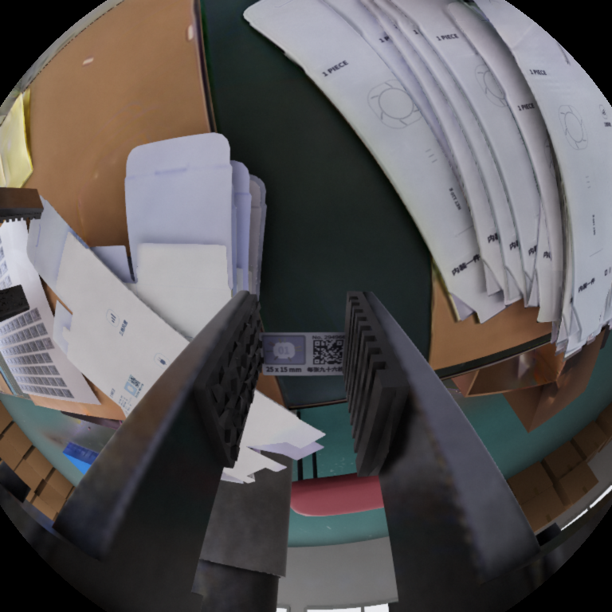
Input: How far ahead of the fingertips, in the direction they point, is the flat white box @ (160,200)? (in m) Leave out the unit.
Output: 0.047
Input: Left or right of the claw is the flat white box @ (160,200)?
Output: left
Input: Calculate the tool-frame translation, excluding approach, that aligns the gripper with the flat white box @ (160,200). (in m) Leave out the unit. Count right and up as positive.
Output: -0.071, 0.042
